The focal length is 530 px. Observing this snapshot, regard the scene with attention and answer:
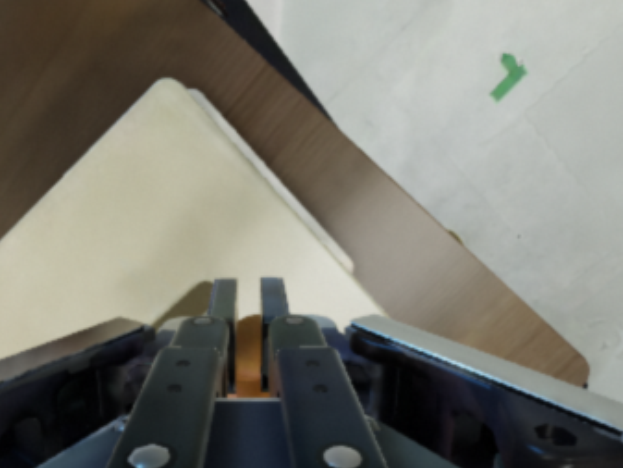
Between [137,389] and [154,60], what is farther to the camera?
[154,60]

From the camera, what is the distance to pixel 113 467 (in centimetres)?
6.3

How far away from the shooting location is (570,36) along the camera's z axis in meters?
1.047

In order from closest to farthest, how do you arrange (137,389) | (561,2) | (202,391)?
(202,391)
(137,389)
(561,2)

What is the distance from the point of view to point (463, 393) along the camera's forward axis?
10.1 cm

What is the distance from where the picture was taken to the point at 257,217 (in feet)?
0.719

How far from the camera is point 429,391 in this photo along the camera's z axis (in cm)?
11.6

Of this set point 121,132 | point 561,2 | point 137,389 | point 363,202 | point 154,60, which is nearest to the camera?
point 137,389

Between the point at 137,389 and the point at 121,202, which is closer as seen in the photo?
the point at 137,389

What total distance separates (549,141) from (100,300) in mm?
1036

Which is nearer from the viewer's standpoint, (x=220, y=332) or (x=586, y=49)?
(x=220, y=332)

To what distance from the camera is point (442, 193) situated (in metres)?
1.077

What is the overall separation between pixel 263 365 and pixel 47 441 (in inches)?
2.16

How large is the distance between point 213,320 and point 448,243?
0.254 m

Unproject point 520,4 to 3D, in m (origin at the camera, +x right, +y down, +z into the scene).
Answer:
(0.363, -0.404, 1.025)

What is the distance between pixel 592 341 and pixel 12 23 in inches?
47.88

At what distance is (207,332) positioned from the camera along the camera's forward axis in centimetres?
11.5

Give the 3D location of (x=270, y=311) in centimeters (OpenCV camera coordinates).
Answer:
(-1.1, 2.0, 13.5)

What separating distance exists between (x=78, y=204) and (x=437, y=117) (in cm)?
92.0

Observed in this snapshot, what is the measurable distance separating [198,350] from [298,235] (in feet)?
0.422

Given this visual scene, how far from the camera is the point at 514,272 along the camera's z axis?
3.702 feet

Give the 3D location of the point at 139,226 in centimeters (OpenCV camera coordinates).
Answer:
(-7.2, -0.3, 21.4)

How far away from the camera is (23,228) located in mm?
208
